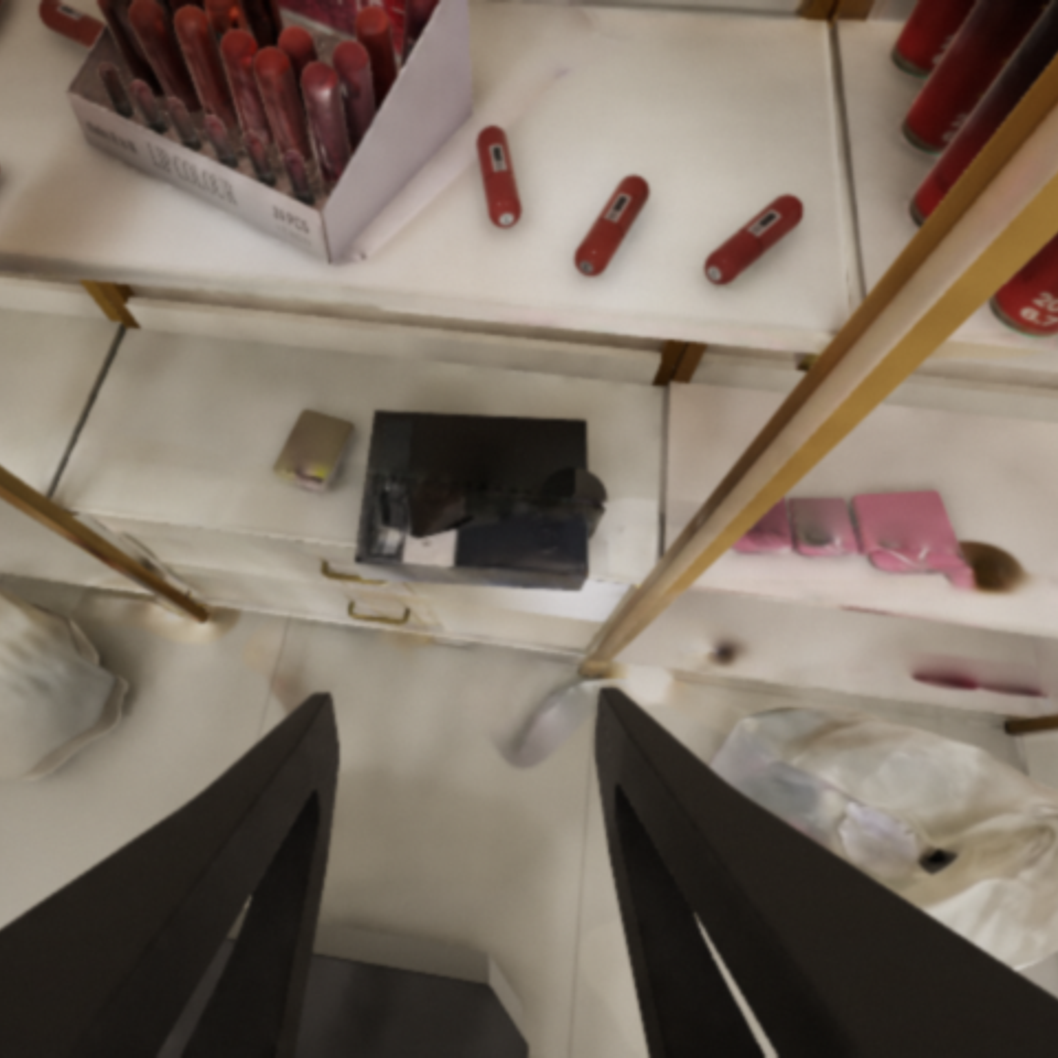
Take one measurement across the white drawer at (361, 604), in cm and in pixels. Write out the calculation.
Physical size ≈ 75.9 cm
Opposite edges: (183, 580), (592, 636)
Apparent size = √((592 - 183)² + (636 - 580)²) = 413 px
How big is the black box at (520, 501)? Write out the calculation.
Physical size ≈ 30.0 cm
Opposite edges: (363, 493), (606, 506)
Apparent size = √((606 - 363)² + (506 - 493)²) = 243 px
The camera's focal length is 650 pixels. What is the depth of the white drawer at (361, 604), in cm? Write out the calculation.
Distance from the camera = focal length × physical size / apparent size = 650 × 75.9 / 413 = 119.5 cm
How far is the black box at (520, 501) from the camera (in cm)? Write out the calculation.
Distance from the camera = focal length × physical size / apparent size = 650 × 30.0 / 243 = 80.2 cm
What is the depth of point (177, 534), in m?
0.945
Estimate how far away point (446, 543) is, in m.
0.775
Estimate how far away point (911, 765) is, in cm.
97.7
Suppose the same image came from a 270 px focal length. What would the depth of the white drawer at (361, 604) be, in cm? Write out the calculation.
Distance from the camera = focal length × physical size / apparent size = 270 × 75.9 / 413 = 49.6 cm
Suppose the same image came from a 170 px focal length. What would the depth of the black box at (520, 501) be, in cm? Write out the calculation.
Distance from the camera = focal length × physical size / apparent size = 170 × 30.0 / 243 = 21.0 cm
